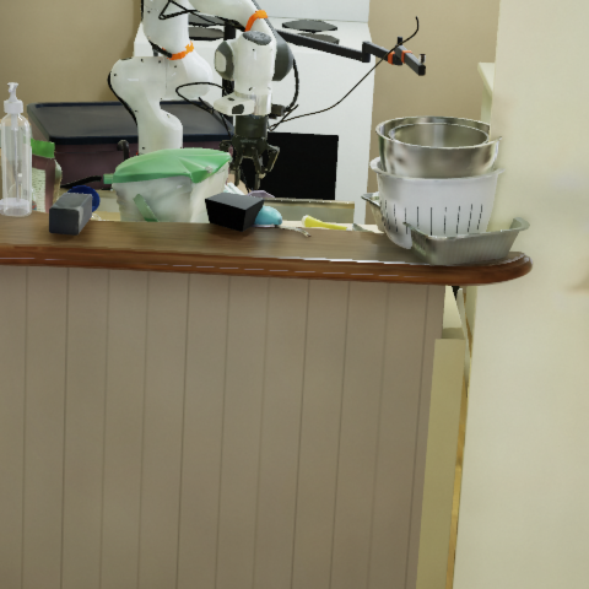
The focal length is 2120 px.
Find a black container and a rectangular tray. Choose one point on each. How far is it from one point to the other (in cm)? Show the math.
Black container: pixel (236, 206), depth ≈ 424.1 cm
Rectangular tray: pixel (476, 252), depth ≈ 413.8 cm
Difference across the image ≈ 48.6 cm
Depth difference = 424.1 - 413.8 = 10.3 cm
Distance = √(difference across the image² + depth difference²) = √(48.6² + 10.3²) = 49.7 cm
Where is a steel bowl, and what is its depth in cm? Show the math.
Location: (398, 142)
Opposite edges: (379, 147), (497, 147)
Span in pixels = 497 - 379 = 118 px
Physical span ≈ 23.2 cm
Distance from the camera = focal length · physical span / span in pixels = 2120 · 23.2 / 118 = 416.8 cm
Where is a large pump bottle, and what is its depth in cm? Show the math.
Location: (21, 171)
Opposite edges: (15, 114), (15, 217)
Span in pixels = 217 - 114 = 103 px
Physical span ≈ 20.6 cm
Distance from the camera = focal length · physical span / span in pixels = 2120 · 20.6 / 103 = 424.0 cm
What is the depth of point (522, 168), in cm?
420.3
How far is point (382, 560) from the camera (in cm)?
438.9
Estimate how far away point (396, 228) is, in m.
4.170
